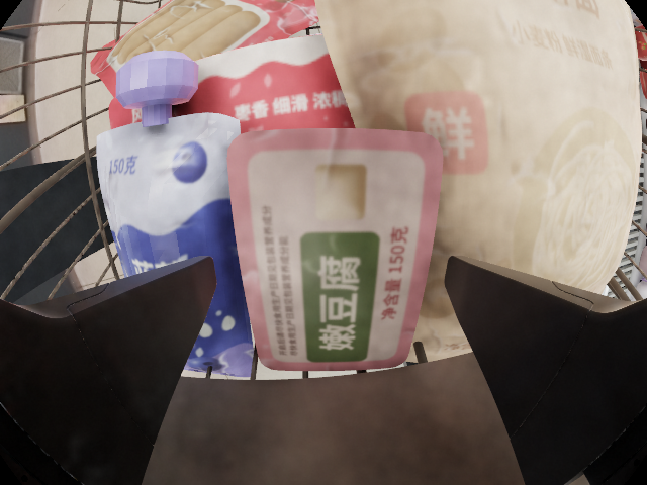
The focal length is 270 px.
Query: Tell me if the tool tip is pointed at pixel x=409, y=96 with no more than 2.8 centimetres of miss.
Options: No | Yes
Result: No
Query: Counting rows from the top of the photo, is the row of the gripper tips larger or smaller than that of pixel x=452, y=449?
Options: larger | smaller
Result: smaller
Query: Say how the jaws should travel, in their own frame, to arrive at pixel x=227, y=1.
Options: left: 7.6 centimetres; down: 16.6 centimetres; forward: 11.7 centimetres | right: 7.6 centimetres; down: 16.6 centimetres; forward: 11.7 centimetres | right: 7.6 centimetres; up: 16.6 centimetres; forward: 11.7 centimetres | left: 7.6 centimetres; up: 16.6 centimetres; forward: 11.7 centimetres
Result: left: 7.6 centimetres; up: 16.6 centimetres; forward: 11.7 centimetres
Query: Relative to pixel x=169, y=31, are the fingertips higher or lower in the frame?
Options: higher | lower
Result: lower
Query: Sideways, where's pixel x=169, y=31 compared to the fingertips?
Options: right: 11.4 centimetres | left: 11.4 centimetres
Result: left: 11.4 centimetres
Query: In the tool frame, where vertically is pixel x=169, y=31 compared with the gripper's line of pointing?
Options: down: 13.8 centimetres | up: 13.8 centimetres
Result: up: 13.8 centimetres
